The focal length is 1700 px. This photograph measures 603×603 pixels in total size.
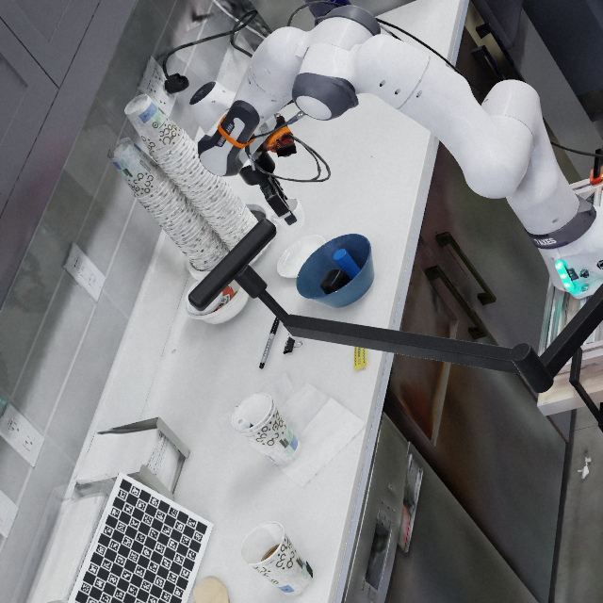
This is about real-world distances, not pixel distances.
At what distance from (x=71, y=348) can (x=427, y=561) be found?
84.6cm

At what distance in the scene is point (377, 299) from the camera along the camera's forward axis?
11.077 ft

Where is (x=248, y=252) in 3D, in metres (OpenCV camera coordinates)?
(-0.080, -0.075, 2.570)

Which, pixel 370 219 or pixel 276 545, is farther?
pixel 370 219

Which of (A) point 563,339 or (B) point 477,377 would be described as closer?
(A) point 563,339

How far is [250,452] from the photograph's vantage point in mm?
3258

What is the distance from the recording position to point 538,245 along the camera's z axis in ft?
10.270

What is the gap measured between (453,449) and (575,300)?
1.375 feet

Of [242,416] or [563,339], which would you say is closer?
[563,339]

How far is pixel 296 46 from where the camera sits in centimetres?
304.3

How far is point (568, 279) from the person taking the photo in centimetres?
314.0

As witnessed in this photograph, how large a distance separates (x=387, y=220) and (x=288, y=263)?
0.238m

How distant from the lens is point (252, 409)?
10.400 feet

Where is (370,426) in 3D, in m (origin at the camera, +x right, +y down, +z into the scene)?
(0.128, 0.230, 3.138)

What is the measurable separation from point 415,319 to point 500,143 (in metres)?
0.590

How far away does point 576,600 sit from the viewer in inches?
146.15

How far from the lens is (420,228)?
3.529 metres
